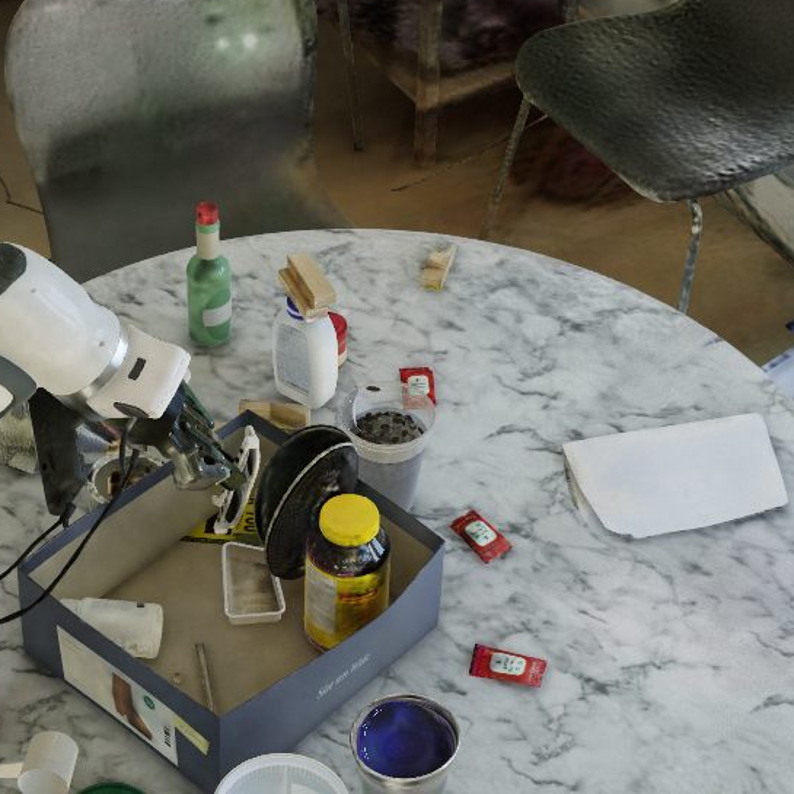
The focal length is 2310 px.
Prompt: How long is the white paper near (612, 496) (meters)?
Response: 0.2 meters

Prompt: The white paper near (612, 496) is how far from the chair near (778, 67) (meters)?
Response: 1.4 meters

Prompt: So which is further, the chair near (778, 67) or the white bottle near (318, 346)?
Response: the chair

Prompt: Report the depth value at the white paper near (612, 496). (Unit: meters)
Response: 2.4 meters

